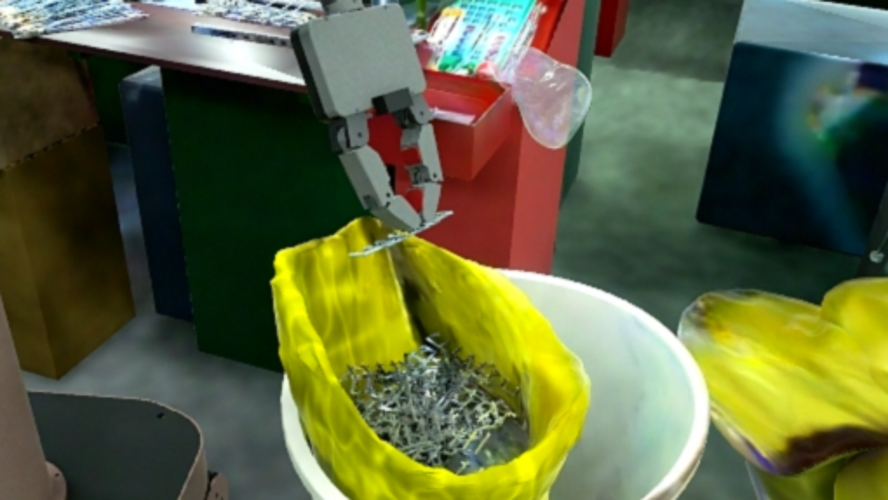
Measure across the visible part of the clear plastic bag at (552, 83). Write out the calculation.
Physical size ≈ 10.6 cm
Endpoints: (518, 106), (576, 69)
Apparent size = √((576 − 518)² + (106 − 69)²) = 69 px
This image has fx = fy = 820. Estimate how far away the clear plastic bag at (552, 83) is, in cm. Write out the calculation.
Distance from the camera = focal length × physical size / apparent size = 820 × 10.6 / 69 = 126.0 cm
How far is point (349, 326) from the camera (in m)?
1.123
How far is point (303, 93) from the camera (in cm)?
118.2
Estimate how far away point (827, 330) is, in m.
1.365
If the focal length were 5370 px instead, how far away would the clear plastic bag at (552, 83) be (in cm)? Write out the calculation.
Distance from the camera = focal length × physical size / apparent size = 5370 × 10.6 / 69 = 825.0 cm
